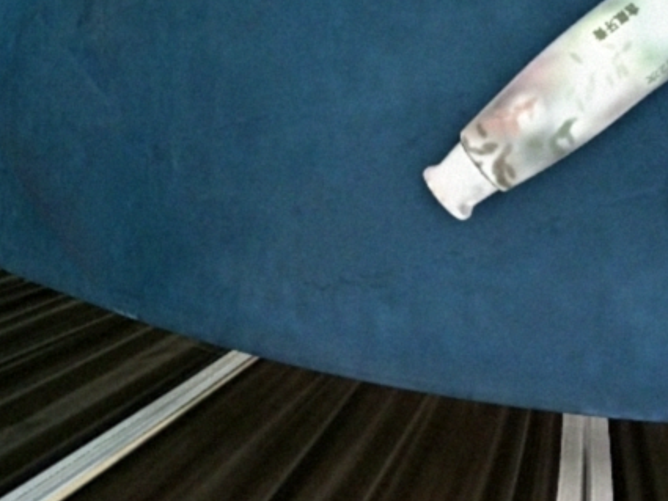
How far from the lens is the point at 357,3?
22.6cm

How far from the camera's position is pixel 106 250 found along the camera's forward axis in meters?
0.36

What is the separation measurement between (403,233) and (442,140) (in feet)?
0.17

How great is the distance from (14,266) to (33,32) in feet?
0.78

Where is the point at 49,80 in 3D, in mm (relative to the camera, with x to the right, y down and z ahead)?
(-249, -137, 356)

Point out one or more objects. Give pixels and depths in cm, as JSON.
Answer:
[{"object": "white toothpaste tube", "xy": [583, 98], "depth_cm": 17.1}]

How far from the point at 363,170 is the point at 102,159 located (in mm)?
213

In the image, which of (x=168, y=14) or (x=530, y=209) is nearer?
(x=530, y=209)

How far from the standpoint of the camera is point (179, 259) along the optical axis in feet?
1.05

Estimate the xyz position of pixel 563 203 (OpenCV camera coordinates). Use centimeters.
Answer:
(10.5, -2.1, 20.6)

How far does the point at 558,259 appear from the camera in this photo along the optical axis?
8.39 inches

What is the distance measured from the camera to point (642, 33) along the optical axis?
0.16 metres

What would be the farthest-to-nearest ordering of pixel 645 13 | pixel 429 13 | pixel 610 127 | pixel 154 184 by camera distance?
pixel 154 184 > pixel 429 13 > pixel 610 127 > pixel 645 13

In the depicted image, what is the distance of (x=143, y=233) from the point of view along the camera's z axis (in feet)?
1.09

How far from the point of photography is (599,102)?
17.0 cm

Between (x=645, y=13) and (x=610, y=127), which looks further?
(x=610, y=127)

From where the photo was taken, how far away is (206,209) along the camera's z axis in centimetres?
30.0

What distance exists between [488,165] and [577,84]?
0.166 ft
